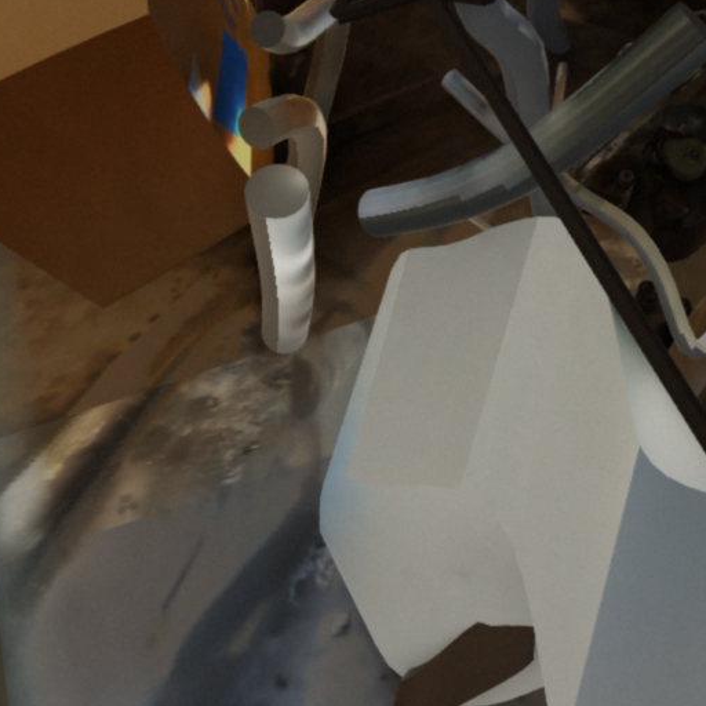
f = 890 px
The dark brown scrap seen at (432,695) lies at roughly 1059 mm from the camera.
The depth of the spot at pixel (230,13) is 1139 mm.
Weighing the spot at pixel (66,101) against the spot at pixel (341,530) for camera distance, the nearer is the spot at pixel (66,101).
